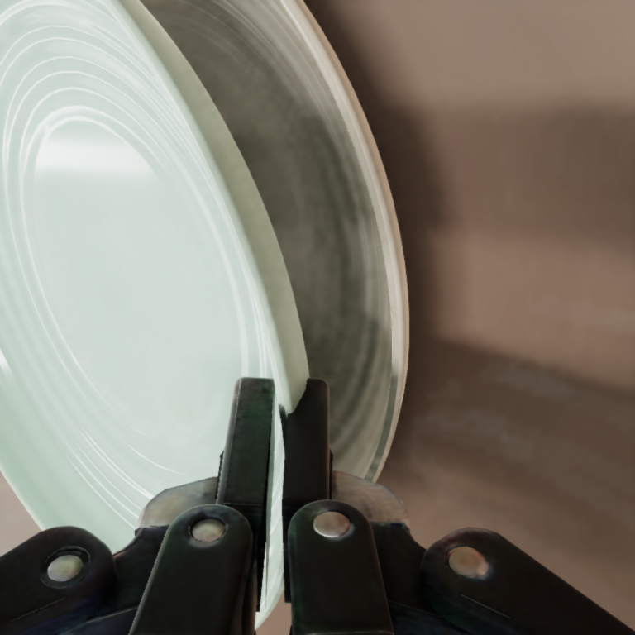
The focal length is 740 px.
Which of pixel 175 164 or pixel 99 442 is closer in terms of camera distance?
pixel 175 164

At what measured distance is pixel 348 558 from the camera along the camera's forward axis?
98 mm

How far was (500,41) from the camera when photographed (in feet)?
0.483

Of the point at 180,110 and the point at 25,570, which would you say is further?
the point at 180,110

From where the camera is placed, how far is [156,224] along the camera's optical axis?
0.188 meters

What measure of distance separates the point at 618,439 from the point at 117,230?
0.448 feet

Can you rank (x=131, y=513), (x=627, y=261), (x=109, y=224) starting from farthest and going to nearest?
(x=131, y=513) → (x=109, y=224) → (x=627, y=261)

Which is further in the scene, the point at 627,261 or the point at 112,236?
the point at 112,236

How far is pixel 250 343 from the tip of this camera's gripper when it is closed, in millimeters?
34

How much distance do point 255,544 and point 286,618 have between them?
0.198 m

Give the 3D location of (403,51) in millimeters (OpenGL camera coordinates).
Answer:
(19, 58, -162)

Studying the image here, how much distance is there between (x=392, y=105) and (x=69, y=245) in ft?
0.367

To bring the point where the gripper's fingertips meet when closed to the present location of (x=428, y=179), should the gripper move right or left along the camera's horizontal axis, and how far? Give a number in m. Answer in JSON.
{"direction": "right", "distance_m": 0.031}

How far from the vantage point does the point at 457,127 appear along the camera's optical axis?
160mm

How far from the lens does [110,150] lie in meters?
0.192

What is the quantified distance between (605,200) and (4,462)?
0.730ft

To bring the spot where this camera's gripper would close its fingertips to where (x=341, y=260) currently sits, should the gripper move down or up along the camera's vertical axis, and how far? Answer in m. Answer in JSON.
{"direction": "up", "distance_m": 0.037}

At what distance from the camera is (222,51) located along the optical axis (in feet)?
0.632

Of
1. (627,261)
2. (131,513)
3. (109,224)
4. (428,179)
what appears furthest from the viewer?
(131,513)

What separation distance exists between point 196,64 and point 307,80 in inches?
1.75

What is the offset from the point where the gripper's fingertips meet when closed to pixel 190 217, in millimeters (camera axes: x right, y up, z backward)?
(-25, 46, -29)

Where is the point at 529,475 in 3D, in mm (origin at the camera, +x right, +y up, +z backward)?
(52, -39, -182)

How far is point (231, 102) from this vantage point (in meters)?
0.197

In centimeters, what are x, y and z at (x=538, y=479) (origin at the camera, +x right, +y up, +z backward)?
(5.4, -3.9, -18.0)

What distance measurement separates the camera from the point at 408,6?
0.158 m

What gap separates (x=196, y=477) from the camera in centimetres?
21.9
